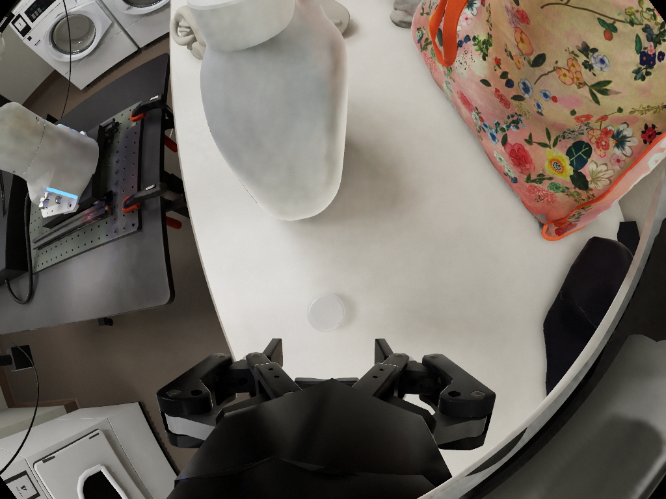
Is point (448,253) less than 6 in away from the gripper tips or not? (Y/N)
N
How far left or right of the fingertips is point (400,112), in inches? Count right as positive.
4.1
Left of the end effector or right of it, where's point (464,73)?
right
